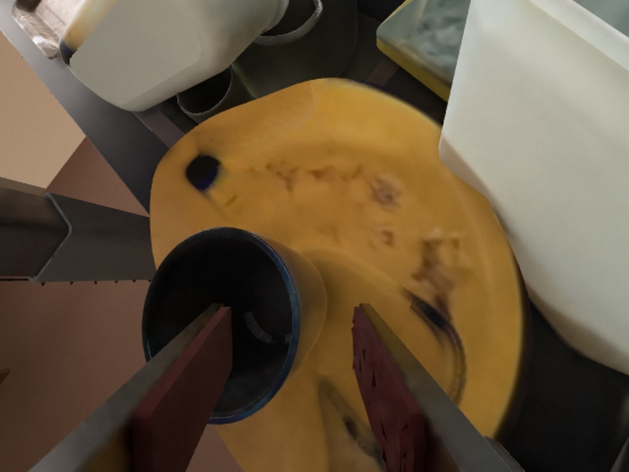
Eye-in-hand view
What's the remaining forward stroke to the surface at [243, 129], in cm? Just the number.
12.1

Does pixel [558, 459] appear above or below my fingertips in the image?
below

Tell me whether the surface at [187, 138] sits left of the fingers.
yep

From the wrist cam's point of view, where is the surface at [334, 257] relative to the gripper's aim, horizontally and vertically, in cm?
right 2.7 and up 0.7

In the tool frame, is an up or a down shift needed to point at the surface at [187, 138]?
up

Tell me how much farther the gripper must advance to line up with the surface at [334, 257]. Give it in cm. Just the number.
9.7

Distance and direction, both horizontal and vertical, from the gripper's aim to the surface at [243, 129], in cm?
left 4.4 and up 10.5

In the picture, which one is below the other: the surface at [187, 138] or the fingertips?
the fingertips

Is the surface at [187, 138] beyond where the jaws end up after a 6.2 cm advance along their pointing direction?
yep

